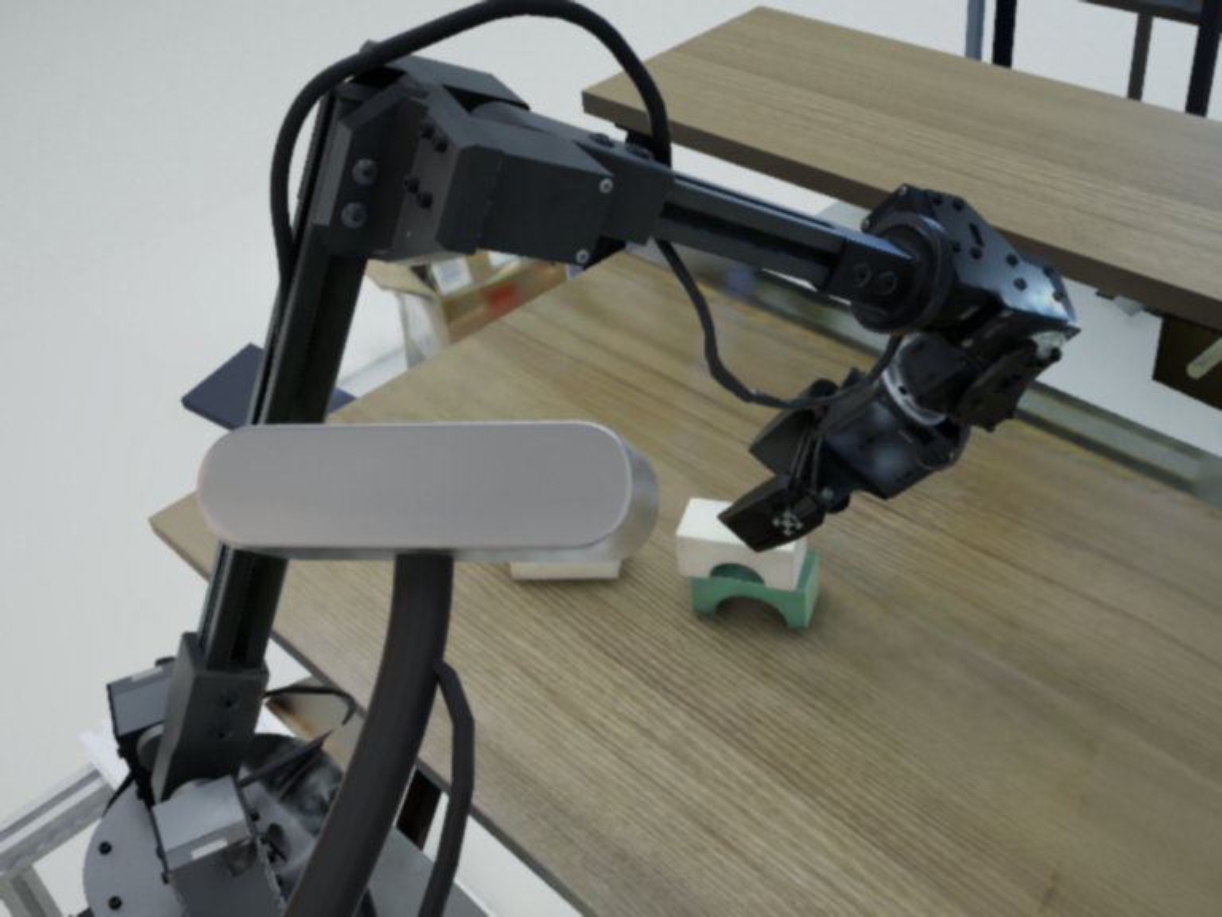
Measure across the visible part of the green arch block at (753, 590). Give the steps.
Real size ≈ 6.6 cm
Endpoints: (690, 590), (817, 590)
Apparent size = 817 - 690 = 127 px
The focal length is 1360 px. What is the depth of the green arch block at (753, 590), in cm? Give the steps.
Distance from the camera = focal length × real size / apparent size = 1360 × 6.6 / 127 = 70.7 cm
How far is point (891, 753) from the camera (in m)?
0.637
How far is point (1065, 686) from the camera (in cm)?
65.7
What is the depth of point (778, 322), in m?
0.934
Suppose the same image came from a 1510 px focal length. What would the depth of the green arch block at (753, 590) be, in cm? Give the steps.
Distance from the camera = focal length × real size / apparent size = 1510 × 6.6 / 127 = 78.5 cm
